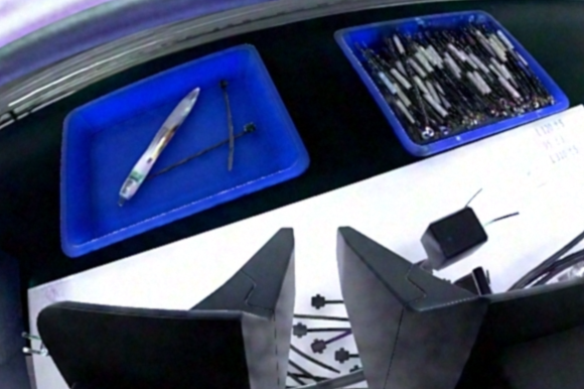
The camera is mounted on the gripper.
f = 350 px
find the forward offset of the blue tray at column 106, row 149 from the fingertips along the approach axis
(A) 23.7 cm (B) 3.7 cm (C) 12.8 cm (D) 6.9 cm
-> A
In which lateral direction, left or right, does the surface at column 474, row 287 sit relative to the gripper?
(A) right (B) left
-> A
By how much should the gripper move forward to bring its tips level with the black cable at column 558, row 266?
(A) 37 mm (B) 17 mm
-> A
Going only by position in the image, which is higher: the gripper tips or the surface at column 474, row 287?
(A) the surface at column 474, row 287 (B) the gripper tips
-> B
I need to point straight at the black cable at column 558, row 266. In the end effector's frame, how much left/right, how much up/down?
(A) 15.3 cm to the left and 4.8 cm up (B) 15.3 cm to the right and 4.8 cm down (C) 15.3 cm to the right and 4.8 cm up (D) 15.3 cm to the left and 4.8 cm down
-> B
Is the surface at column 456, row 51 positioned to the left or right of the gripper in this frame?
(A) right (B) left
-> A
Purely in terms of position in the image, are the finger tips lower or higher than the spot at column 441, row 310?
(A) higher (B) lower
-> A
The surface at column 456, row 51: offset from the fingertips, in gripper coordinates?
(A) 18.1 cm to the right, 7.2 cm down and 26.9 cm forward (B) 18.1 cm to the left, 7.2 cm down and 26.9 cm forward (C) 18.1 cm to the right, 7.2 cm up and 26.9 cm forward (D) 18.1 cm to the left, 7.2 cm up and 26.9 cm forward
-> C
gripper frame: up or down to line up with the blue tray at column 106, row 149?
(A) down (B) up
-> A
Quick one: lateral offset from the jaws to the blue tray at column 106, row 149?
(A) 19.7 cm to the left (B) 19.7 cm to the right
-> A
